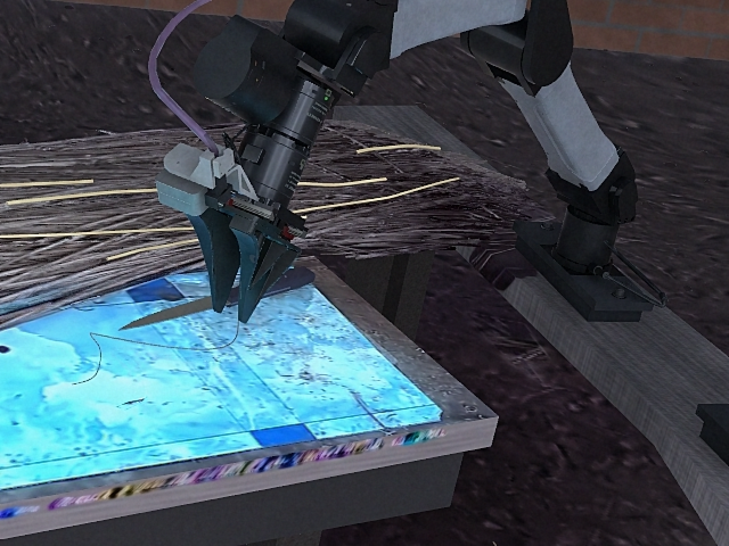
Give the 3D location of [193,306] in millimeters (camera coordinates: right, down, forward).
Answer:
(-152, 30, 1346)

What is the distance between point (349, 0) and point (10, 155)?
1.384 feet

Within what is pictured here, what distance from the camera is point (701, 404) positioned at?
145.0 centimetres

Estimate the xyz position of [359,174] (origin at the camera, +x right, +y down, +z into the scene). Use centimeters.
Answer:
(-0.6, -11.1, 171.8)

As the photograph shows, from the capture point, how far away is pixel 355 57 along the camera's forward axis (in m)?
1.236

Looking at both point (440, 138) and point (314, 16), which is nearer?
point (314, 16)

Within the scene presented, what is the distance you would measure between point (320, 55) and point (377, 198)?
0.429 meters

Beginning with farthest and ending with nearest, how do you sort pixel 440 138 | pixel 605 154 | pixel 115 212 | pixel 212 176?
pixel 440 138 → pixel 605 154 → pixel 115 212 → pixel 212 176

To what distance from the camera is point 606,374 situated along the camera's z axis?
1.561 meters

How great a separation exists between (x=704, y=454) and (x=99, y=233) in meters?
0.600

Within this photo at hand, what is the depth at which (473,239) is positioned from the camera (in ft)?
5.493

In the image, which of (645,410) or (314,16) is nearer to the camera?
(314,16)

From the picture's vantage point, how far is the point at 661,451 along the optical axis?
1472mm

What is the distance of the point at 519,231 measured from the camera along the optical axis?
1783mm

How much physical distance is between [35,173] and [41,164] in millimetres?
25

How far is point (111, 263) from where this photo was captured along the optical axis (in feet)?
4.558

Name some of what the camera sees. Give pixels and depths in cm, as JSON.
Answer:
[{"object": "knife", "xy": [155, 317], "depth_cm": 131.1}]

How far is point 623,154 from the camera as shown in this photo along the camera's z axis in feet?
5.338
